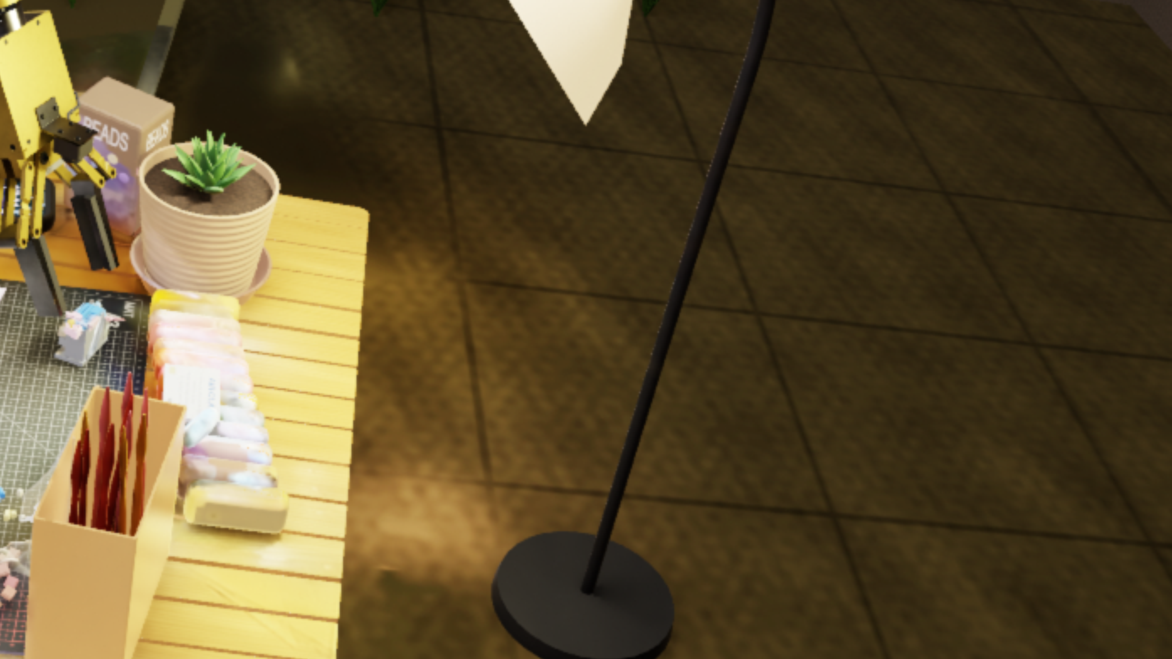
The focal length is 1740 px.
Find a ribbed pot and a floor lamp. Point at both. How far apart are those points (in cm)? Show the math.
Ribbed pot: at (179, 204), depth ≈ 153.5 cm
Floor lamp: at (582, 41), depth ≈ 128.4 cm
Gap in the image plane ≈ 35.5 cm
Depth gap = 153.5 - 128.4 = 25.1 cm
Distance = √(gap in the image plane² + depth gap²) = √(35.5² + 25.1²) = 43.5 cm
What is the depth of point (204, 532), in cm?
134.8
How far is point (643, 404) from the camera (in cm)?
161.8
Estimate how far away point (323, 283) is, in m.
1.66
